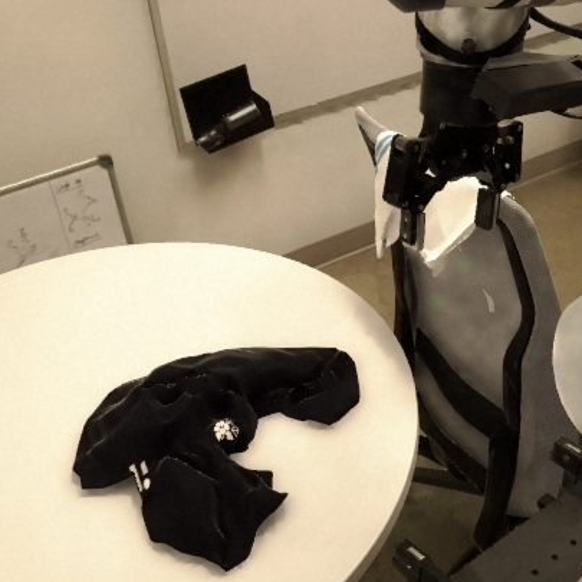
Depth to the black shirt at (187,424), please. (Unit: cm) Roughly is fine. Just the number.
103
Let me know the depth of the point at (361,561). (Unit: cm) Roughly is fine. Just the number.
91
Depth of the point at (437,15) from the viewer, in cm? Roughly is fine. Just the number.
63
Who's farther from the camera here, the point at (469,520) or the point at (454,35)?
point at (469,520)
Seen from the camera, which is farther off, the point at (430,111) or the point at (331,385)?
point at (331,385)
How far off is the point at (518,417) from whoever took this picture, in cm? Roughly is fine. Just the number.
120
